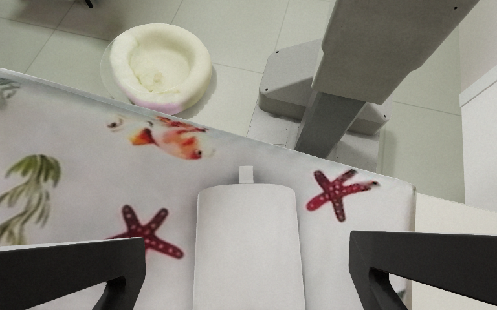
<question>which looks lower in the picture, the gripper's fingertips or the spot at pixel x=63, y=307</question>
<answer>the spot at pixel x=63, y=307</answer>
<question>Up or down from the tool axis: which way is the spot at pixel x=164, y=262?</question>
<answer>down</answer>
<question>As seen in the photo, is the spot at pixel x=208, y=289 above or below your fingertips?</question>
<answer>below</answer>
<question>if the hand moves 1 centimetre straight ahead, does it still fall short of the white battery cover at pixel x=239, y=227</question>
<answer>yes</answer>
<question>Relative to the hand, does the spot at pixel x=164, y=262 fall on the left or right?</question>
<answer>left</answer>
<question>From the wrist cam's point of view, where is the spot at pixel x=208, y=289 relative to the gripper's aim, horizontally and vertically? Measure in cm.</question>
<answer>left 1.5 centimetres; down 2.3 centimetres</answer>
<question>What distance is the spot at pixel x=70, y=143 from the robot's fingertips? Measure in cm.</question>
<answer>~11.9 centimetres</answer>
